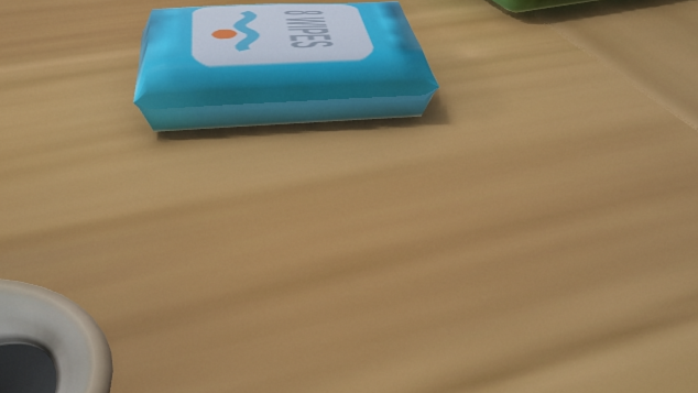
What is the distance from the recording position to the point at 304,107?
0.275 metres

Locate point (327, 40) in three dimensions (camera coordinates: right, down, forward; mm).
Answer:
(-6, -45, 280)

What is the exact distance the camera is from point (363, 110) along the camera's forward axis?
0.278 m

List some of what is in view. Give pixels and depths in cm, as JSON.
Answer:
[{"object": "small blue package", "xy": [283, 72], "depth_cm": 26.9}]

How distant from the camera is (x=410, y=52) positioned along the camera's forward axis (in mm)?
275

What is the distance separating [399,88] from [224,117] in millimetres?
50

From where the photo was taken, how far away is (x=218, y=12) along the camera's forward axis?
0.299m

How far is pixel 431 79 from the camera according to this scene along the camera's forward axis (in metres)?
0.275

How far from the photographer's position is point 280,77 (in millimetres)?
269

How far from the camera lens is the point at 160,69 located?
0.266 meters

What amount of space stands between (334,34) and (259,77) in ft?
0.096

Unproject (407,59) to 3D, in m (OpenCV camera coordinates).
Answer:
(0.016, -0.038, 0.273)

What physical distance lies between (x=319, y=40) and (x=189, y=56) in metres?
0.037

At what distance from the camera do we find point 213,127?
0.277m
